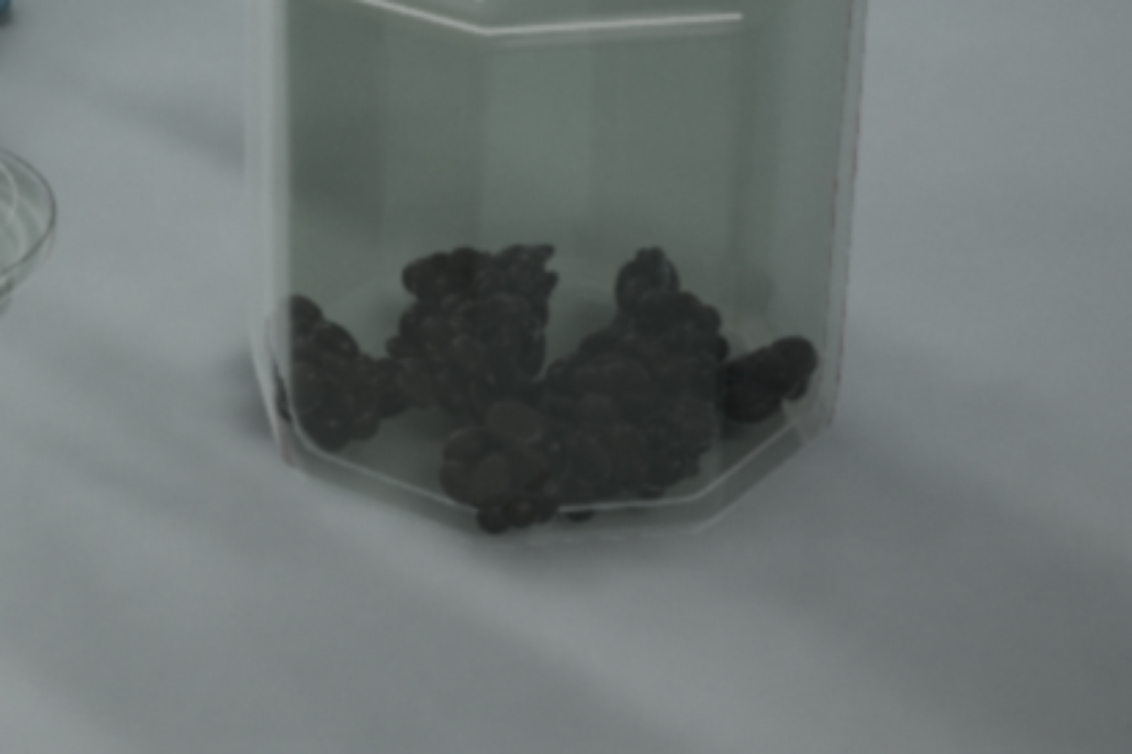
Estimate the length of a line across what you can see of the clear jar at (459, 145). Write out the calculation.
True size ≈ 11.6 cm
Opposite edges: (245, 145), (856, 145)
Size in pixels = 856 - 245 = 611 px
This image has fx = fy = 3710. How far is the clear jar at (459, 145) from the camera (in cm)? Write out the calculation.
Depth = focal length × true size / size in pixels = 3710 × 11.6 / 611 = 70.4 cm
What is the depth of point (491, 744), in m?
0.642
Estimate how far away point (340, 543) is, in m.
0.704
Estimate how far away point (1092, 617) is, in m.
0.679
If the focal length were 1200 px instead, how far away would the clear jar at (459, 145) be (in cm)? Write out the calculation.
Depth = focal length × true size / size in pixels = 1200 × 11.6 / 611 = 22.8 cm
